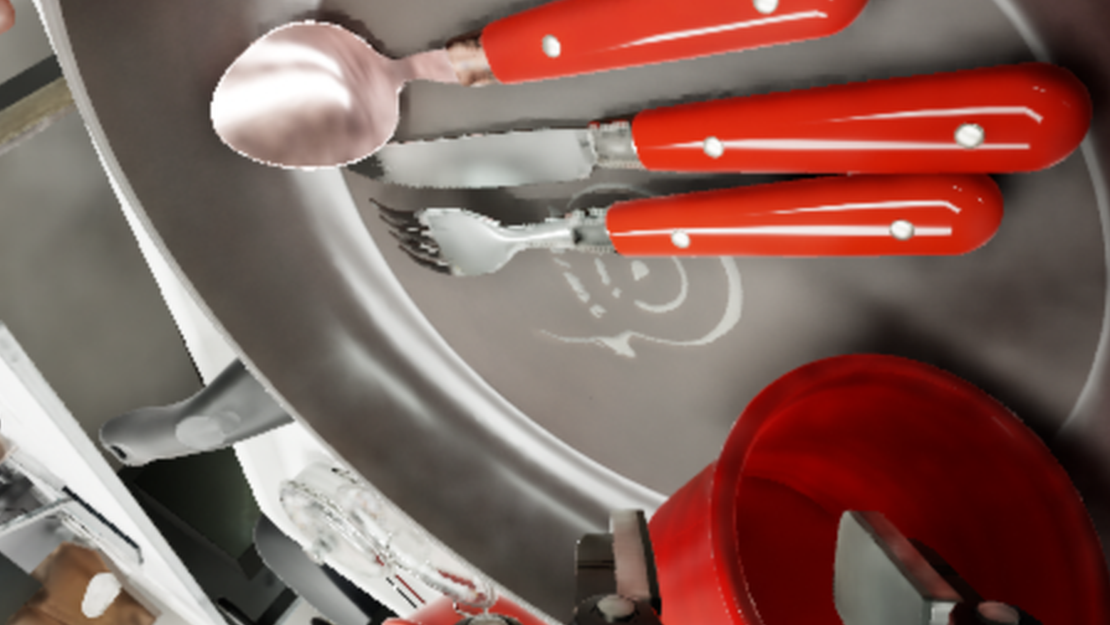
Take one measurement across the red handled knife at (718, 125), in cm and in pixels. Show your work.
Real size ≈ 13.3 cm
Opposite edges: (490, 132), (1092, 114)
Apparent size = √((1092 - 490)² + (132 - 114)²) = 602 px
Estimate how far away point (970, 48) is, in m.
0.142
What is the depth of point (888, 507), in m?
0.232
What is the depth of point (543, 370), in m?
0.295
